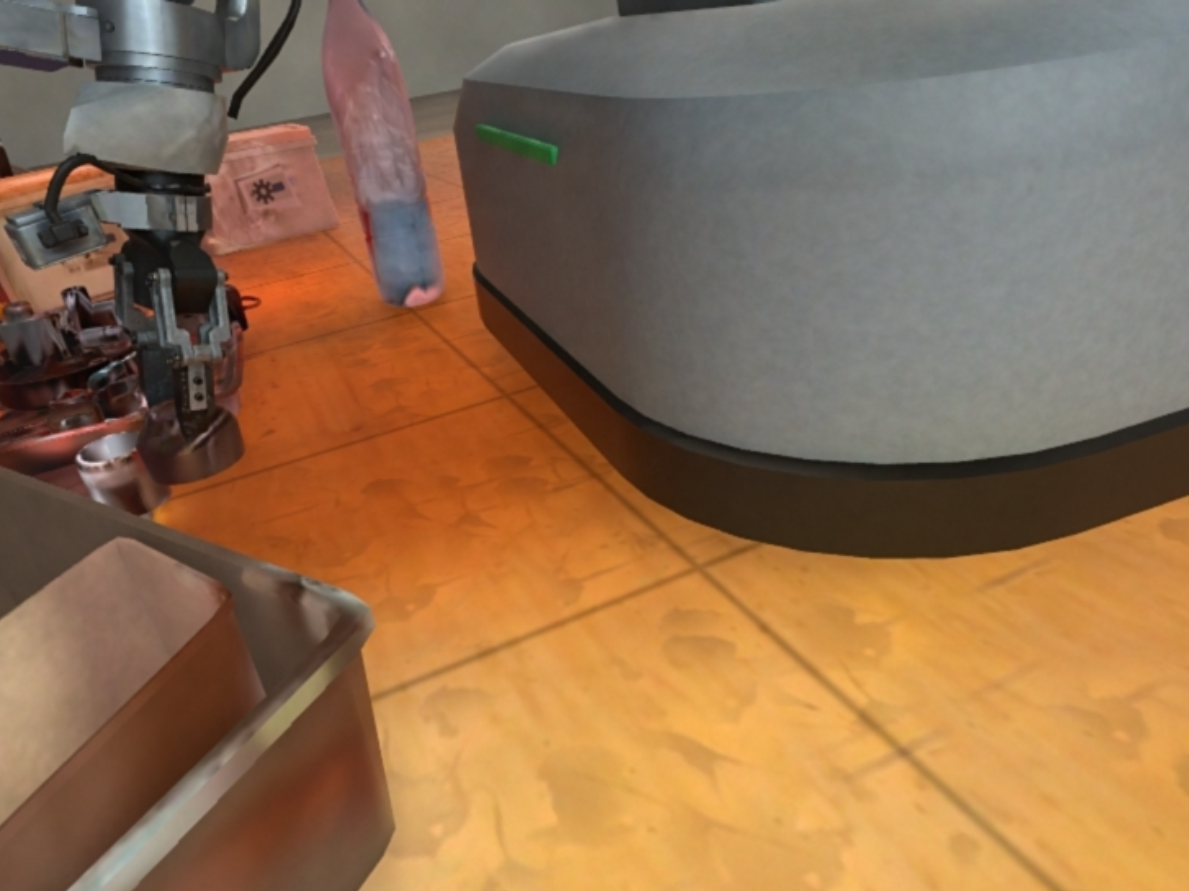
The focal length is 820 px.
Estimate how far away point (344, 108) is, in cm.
83.3
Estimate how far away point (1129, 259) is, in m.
0.302
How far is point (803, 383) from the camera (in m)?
0.340
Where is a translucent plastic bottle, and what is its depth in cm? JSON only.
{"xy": [368, 74], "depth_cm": 81.7}
